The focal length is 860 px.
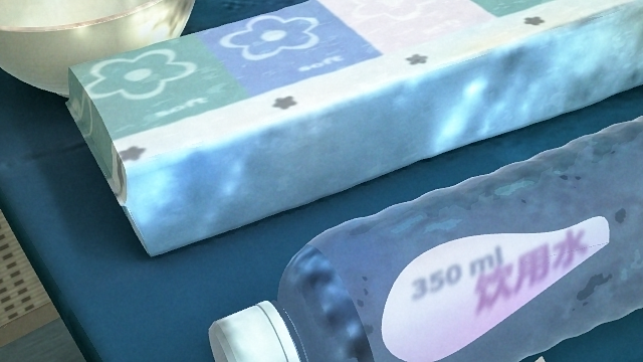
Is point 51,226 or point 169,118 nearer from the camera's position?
point 169,118

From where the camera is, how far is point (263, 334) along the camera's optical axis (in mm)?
233

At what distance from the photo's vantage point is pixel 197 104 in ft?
1.03

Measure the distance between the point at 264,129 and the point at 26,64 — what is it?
0.12 metres

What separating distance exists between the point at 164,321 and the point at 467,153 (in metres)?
0.14

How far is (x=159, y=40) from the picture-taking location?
373 millimetres

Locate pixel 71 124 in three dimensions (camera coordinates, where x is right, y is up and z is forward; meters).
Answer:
(-0.113, 0.026, 0.388)

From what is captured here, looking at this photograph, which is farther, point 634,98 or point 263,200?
point 634,98

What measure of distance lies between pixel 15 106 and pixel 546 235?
0.875 feet

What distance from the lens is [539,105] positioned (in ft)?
1.19

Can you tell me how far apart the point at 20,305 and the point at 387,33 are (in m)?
0.98

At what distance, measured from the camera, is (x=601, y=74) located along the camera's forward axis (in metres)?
0.37

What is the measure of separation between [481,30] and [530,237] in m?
0.13

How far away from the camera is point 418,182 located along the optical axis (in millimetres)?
346

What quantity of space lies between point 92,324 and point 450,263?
0.13 m

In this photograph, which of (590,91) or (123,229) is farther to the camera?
(590,91)

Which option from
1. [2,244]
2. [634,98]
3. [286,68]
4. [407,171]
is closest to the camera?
[286,68]

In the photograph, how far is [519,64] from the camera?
34.4 cm

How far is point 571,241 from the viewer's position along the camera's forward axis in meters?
0.24

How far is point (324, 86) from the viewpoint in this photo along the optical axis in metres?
0.32

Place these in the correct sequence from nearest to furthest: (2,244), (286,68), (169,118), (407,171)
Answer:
1. (169,118)
2. (286,68)
3. (407,171)
4. (2,244)

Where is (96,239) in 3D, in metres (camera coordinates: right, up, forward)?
(-0.086, -0.023, 0.329)

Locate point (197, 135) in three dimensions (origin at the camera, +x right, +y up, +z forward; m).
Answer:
(-0.043, 0.016, 0.300)
